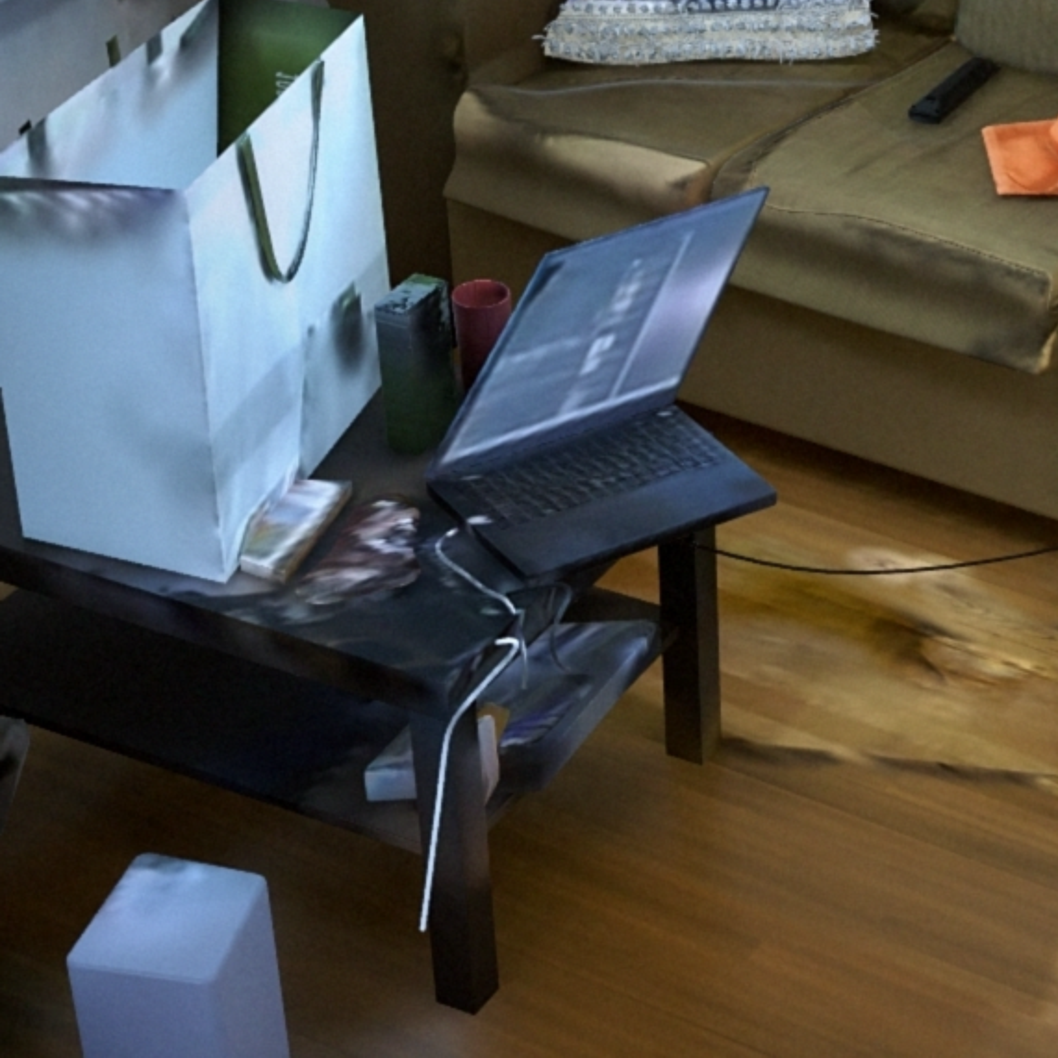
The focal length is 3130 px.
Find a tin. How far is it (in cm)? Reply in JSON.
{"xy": [425, 332], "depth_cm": 345.2}
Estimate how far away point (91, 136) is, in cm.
333.7
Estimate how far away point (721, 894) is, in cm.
356.4
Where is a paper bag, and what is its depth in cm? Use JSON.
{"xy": [212, 158], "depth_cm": 361.0}
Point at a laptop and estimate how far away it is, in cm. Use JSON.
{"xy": [653, 473], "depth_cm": 345.4}
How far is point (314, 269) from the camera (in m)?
3.406
